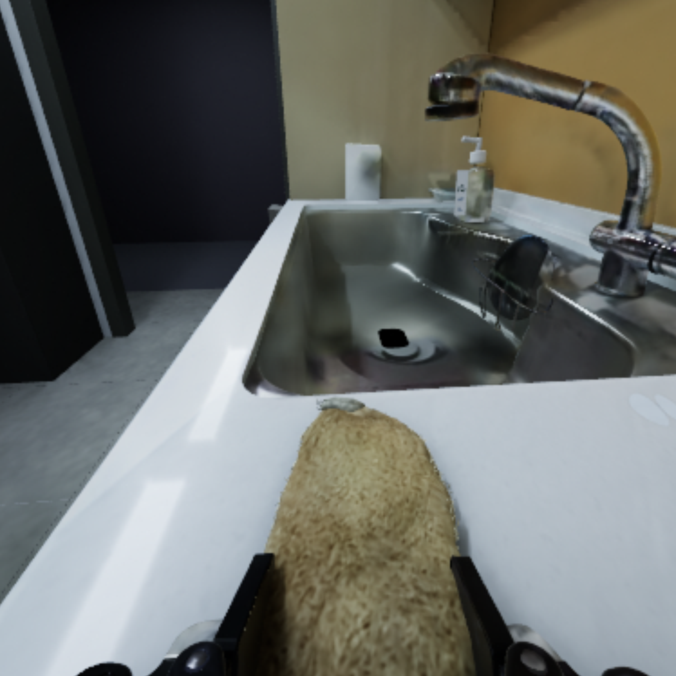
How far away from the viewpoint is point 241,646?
0.105m

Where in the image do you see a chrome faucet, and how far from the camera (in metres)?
(619, 237), 0.375 metres

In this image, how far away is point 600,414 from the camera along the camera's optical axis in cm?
21.5

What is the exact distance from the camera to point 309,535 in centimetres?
14.7

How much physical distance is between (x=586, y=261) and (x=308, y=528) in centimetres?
59.5

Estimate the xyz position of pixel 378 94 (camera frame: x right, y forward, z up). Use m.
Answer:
(0.129, 0.892, 0.739)

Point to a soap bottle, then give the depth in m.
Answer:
(481, 178), 0.725 m

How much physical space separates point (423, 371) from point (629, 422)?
16.09 inches

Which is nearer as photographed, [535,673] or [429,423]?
[535,673]

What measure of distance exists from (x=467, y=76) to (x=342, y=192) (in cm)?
77.4

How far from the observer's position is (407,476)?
0.165 meters

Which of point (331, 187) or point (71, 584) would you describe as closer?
point (71, 584)

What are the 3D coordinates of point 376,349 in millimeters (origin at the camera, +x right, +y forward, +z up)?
(85, 684, -7)

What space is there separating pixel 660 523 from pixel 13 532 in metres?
1.502

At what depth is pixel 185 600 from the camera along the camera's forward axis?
15.0cm

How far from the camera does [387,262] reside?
3.403ft

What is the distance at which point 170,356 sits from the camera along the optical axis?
188.0 centimetres

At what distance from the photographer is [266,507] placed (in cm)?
17.8

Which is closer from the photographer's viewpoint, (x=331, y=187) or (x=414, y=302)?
(x=414, y=302)
